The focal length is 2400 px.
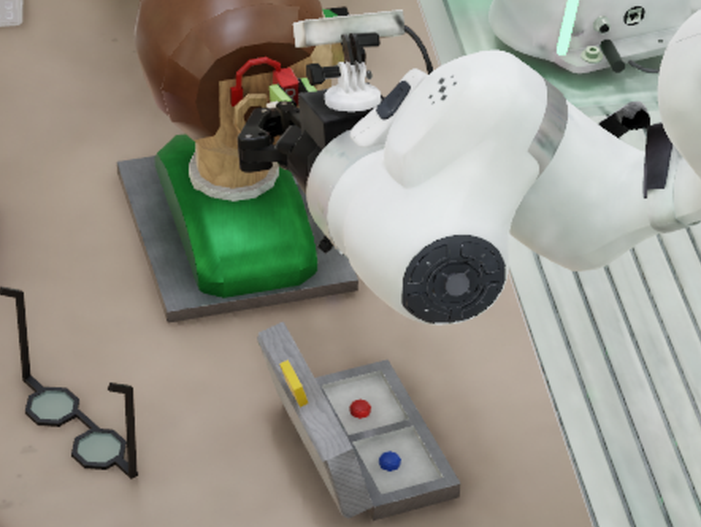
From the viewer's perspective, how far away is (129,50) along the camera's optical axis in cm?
222.2

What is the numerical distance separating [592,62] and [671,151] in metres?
0.856

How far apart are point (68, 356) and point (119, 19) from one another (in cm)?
46.3

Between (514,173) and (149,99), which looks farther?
(149,99)

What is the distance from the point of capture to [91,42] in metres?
2.230

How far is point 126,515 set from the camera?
5.839 feet

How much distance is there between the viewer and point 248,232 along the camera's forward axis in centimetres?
194.4

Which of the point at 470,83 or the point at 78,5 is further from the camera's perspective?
the point at 78,5

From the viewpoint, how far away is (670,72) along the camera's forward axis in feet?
4.572

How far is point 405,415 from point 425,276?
335mm

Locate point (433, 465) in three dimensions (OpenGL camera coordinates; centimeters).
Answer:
(6.3, -15.2, -180.8)

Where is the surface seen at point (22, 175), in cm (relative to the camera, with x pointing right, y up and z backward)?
(-28.3, 7.6, -207.9)

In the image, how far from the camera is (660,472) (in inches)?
79.97

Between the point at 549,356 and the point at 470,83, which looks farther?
the point at 549,356

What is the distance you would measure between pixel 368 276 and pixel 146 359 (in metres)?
0.385

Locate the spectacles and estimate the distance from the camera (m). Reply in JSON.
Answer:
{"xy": [61, 411], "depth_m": 1.855}

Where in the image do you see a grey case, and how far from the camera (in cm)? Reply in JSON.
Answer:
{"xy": [371, 427], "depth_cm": 183.8}

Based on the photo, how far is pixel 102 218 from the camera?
80.23 inches

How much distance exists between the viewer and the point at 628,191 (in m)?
1.579
